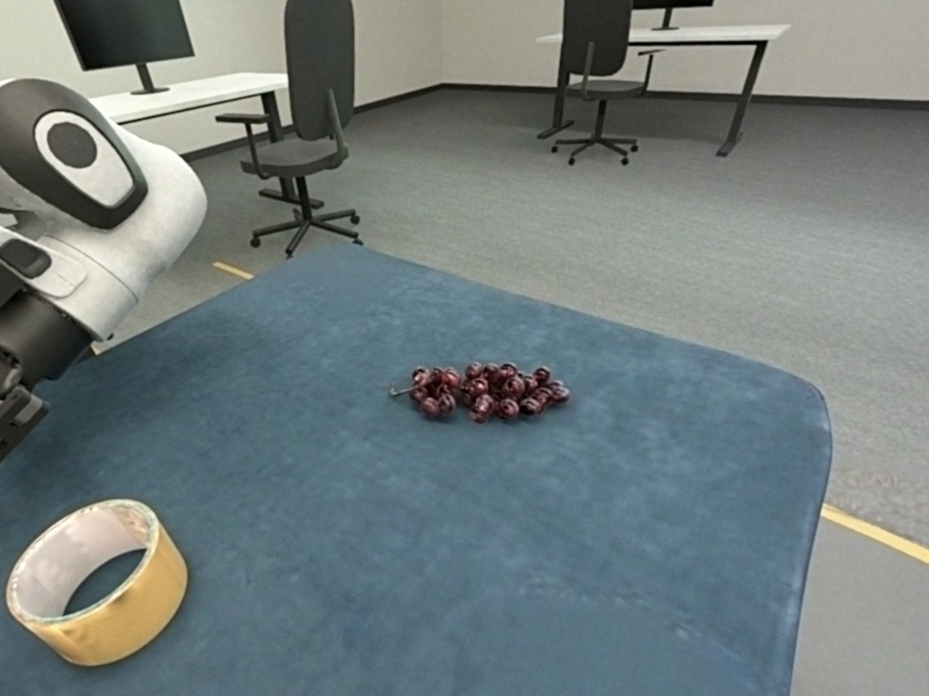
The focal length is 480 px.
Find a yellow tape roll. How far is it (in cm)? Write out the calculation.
Pixel: (75, 541)
Edge pixels: (54, 524), (142, 646)
Span in pixels = √((142 - 54)² + (646 - 524)²) = 150 px
Physical span ≈ 10.2 cm
Distance = focal length · physical span / span in pixels = 480 · 10.2 / 150 = 32.6 cm
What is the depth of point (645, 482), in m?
0.391
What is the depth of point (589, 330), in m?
0.567
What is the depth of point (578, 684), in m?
0.281
